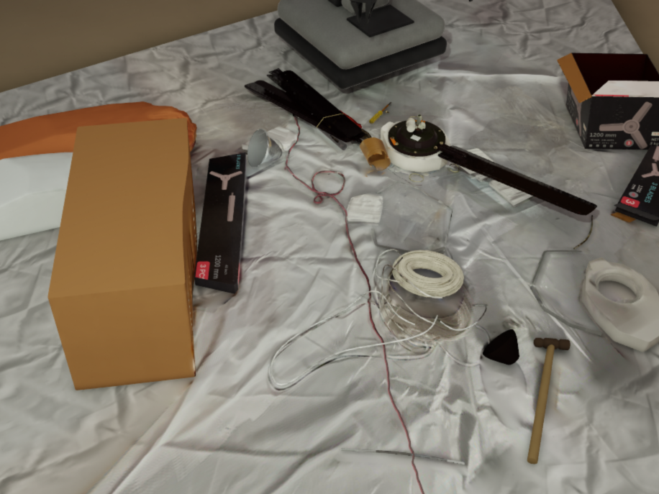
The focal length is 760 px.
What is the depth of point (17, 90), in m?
2.801
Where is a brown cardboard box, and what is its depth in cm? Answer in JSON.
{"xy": [147, 218], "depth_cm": 184.5}
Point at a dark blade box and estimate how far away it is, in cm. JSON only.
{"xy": [650, 179], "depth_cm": 241.8}
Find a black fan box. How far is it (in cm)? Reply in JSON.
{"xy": [603, 98], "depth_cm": 244.7}
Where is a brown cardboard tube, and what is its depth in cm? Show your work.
Pixel: (380, 159)
Opposite edges: (367, 138), (383, 169)
Span in the image = sqrt((383 - 367)^2 + (169 - 138)^2) = 35 px
Real span: about 11.6 cm
Depth = focal length * real span / span in the image = 760 * 11.6 / 35 = 251.9 cm
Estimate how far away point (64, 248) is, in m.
1.775
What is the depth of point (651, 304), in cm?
204.6
